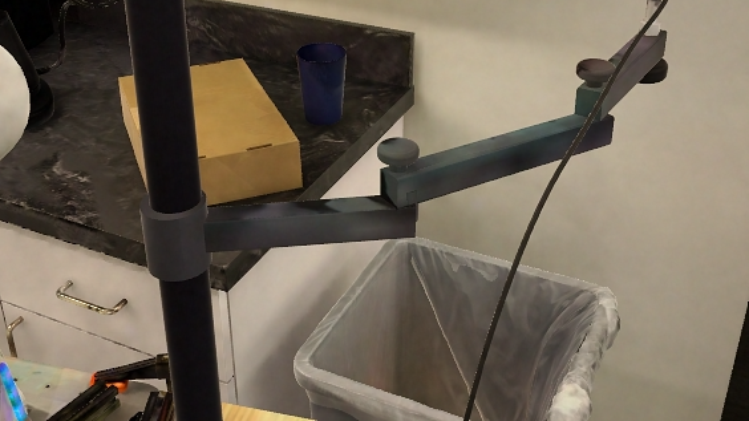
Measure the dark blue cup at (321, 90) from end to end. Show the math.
True span ~ 13.7 cm
Endpoints: (321, 42), (321, 124)
Span in pixels = 124 - 42 = 82 px
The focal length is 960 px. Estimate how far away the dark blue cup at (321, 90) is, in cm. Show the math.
Depth = focal length * true span / span in pixels = 960 * 13.7 / 82 = 160.4 cm
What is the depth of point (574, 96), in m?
1.586
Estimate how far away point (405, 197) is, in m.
0.631
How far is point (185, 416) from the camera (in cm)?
70.7
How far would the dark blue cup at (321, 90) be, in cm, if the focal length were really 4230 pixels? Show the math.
Depth = focal length * true span / span in pixels = 4230 * 13.7 / 82 = 706.7 cm
